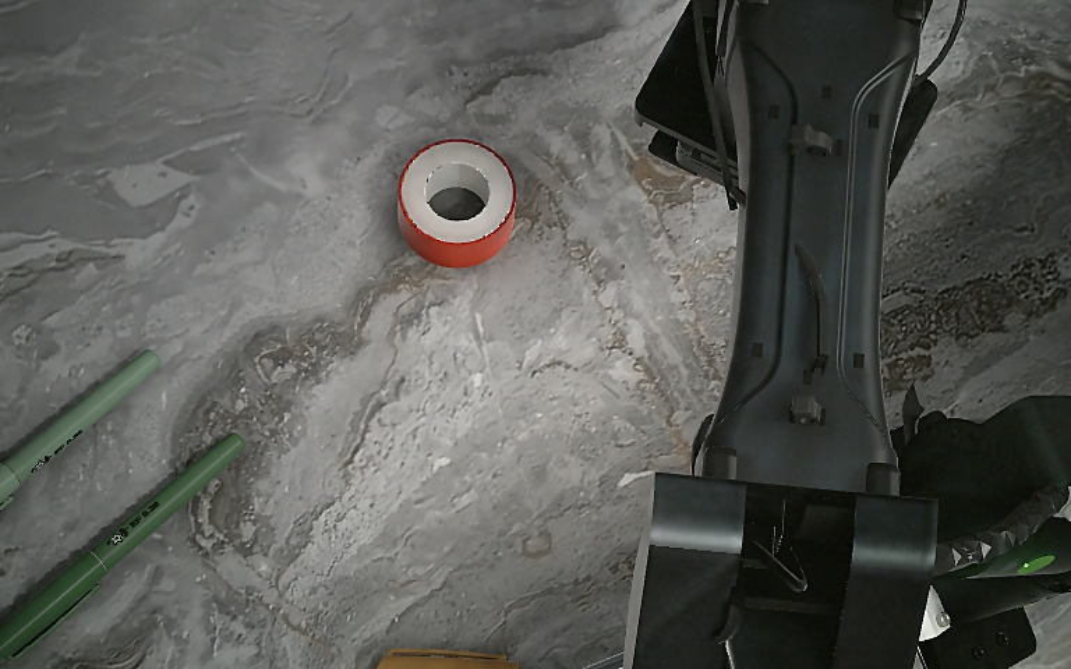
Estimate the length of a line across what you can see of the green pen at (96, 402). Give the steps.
True size ~ 7.9 cm
Edge pixels: (12, 473), (155, 354)
Size in pixels = sqrt((155 - 12)**2 + (473 - 354)**2) = 186 px
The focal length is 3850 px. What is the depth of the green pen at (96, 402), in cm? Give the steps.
Depth = focal length * true size / size in pixels = 3850 * 7.9 / 186 = 163.5 cm
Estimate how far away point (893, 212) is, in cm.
166.3
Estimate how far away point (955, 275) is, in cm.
165.3
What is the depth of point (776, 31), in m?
1.282
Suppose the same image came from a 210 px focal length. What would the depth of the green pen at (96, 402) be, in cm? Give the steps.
Depth = focal length * true size / size in pixels = 210 * 7.9 / 186 = 8.9 cm
